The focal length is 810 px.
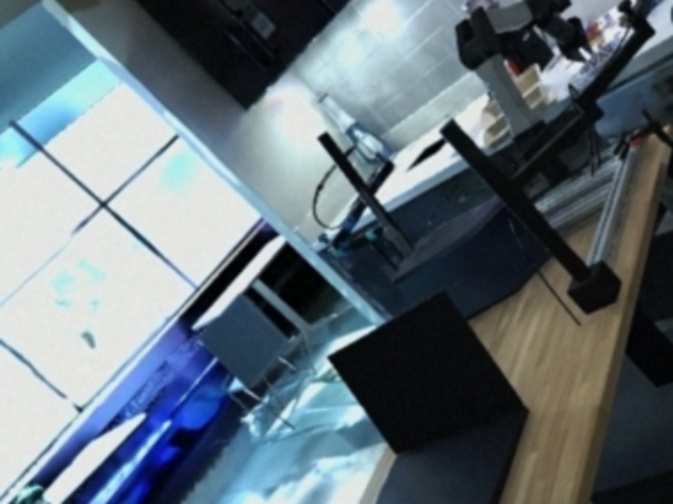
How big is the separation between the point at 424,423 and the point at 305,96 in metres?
2.58

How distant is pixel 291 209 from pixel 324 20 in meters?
0.98

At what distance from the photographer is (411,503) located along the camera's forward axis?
1.38 m

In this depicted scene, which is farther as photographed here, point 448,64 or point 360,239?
point 448,64

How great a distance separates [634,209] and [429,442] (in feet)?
2.08

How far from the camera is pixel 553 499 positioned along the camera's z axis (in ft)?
3.65

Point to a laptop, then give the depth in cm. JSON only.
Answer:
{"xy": [445, 423], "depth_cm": 145.5}

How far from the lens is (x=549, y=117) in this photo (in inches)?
88.52

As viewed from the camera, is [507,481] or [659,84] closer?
[507,481]

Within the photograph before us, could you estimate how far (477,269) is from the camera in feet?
5.75

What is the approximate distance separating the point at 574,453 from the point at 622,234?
57.7 cm

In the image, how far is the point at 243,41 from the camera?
3299mm

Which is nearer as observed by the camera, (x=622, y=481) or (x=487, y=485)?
(x=487, y=485)

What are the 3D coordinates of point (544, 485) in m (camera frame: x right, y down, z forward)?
(0.304, 0.342, 1.152)

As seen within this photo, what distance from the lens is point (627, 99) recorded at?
6.643 feet

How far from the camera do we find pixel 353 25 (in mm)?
3366

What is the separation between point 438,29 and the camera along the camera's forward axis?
3.10 m

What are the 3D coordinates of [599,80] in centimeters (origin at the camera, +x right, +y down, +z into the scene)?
(44.9, -29.4, 134.4)
